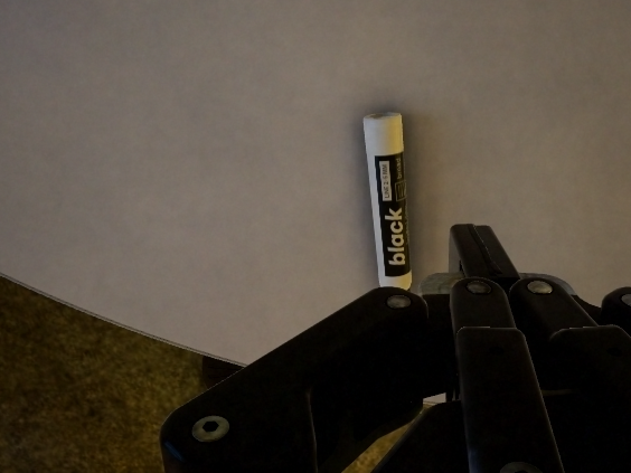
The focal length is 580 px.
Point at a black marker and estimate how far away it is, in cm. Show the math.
Position in the image: (378, 140)
Edges: (371, 202), (405, 200)
Size in the image = √((405 - 371)² + (202 - 200)²) = 34 px
Real size ≈ 1.7 cm
Distance from the camera = focal length × real size / size in the image = 580 × 1.7 / 34 = 29.0 cm
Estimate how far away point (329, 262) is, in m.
0.316
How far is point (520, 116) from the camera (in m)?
0.291
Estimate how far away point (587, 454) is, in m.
0.083
